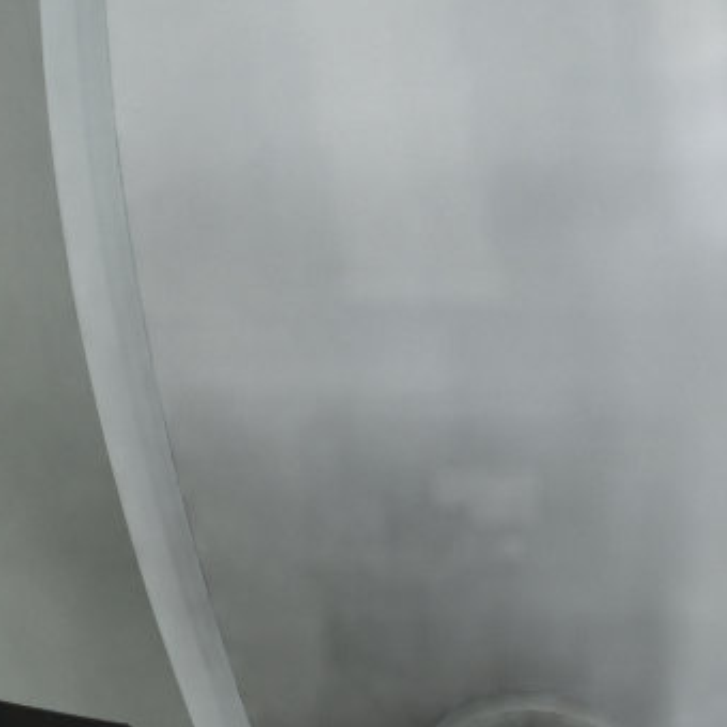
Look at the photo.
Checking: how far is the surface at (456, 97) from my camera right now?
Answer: about 12.6 centimeters
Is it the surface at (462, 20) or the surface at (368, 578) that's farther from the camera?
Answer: the surface at (368, 578)
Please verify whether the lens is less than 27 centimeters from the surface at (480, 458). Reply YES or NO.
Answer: YES
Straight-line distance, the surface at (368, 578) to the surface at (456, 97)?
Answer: about 9.4 centimeters
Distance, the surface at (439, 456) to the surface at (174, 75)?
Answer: about 8.8 centimeters
